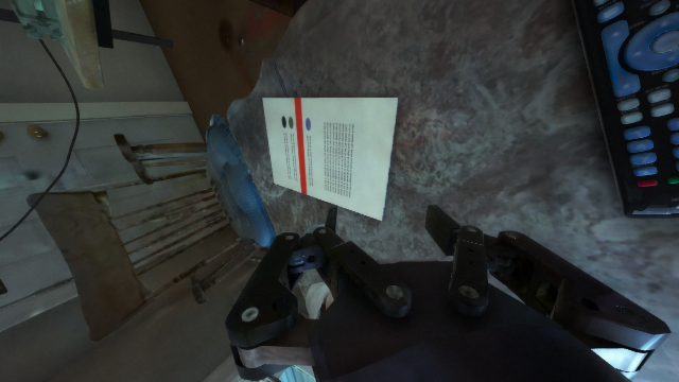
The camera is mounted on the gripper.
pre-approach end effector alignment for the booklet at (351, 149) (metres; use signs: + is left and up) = [+0.020, +0.038]
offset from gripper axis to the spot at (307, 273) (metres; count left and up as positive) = [+0.109, -0.246]
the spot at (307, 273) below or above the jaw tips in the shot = below
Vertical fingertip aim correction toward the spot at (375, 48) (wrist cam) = up
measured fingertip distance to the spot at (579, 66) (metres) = 0.172
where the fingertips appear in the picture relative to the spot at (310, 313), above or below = above
